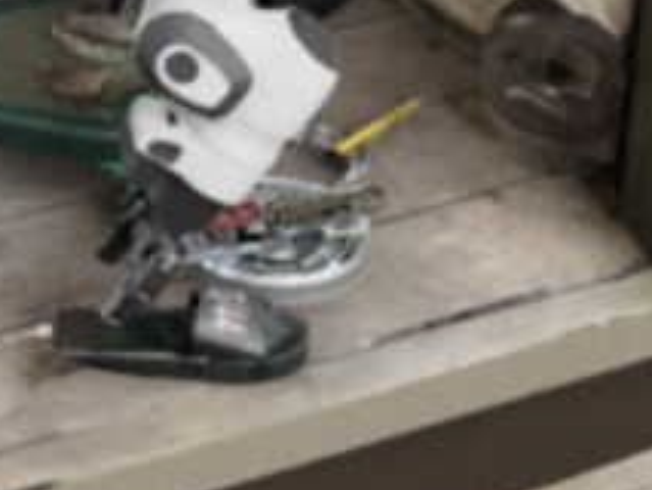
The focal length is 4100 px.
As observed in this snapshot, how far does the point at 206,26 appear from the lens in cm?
365.4

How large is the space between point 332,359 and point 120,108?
0.342 m

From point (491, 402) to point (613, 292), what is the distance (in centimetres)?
17.4

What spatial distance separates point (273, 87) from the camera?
367.3 cm

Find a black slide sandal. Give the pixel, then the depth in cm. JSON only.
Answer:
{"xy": [258, 335], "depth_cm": 383.9}

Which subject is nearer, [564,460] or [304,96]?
[304,96]

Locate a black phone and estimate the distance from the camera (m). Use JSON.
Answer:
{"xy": [157, 338], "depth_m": 3.850}

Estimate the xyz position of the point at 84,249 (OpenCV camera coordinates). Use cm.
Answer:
(-23.7, 0.5, 402.4)

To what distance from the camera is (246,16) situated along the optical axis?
3673 mm

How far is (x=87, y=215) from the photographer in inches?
160.37

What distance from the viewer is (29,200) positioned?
4090mm

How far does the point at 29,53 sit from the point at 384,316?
0.459 metres

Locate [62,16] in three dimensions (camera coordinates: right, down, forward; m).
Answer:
(-0.267, -0.232, 4.155)

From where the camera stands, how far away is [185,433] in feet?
12.425

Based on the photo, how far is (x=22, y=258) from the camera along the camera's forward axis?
13.140 ft

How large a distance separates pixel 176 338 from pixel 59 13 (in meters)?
0.465

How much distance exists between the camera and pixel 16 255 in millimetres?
4009
